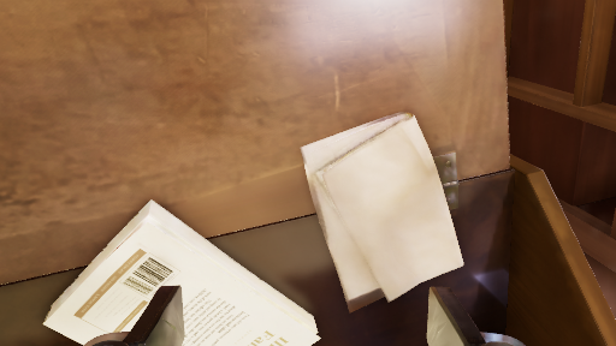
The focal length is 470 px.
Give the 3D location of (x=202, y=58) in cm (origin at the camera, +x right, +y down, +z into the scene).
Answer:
(-8.3, -9.1, 37.2)

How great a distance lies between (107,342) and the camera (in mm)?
122

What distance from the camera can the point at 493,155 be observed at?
0.452m

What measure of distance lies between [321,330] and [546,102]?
78.5 cm

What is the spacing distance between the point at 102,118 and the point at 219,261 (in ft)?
0.487

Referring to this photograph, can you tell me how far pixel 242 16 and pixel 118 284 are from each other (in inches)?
9.25

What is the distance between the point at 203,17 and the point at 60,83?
119 millimetres

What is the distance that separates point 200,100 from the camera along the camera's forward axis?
0.379m

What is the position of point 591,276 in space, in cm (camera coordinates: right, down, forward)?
(24.8, 9.1, 41.1)

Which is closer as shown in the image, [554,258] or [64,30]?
[64,30]

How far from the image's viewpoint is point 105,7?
1.143 ft

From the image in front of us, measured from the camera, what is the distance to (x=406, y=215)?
17.35 inches

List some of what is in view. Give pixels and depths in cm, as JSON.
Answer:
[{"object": "beige paper", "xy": [367, 230], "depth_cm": 44.0}]

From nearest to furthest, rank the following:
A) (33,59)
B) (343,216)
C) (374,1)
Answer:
(33,59) < (374,1) < (343,216)

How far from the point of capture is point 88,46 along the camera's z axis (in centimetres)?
35.2

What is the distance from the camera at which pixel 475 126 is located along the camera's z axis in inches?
17.34

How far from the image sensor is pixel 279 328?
1.399ft

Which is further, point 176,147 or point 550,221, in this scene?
point 550,221
